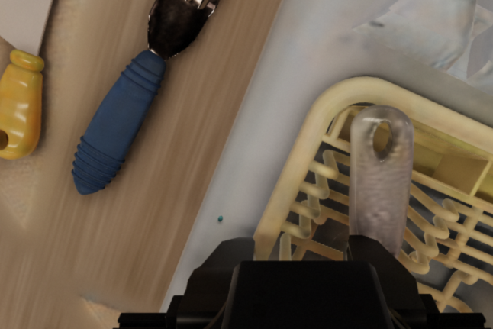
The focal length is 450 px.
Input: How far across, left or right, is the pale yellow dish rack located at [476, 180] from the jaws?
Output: Should be 64 millimetres to the right.
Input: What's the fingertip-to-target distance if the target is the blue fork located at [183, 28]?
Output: Around 137 millimetres to the blue fork.
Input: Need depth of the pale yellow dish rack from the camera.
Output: It's 163 millimetres away.
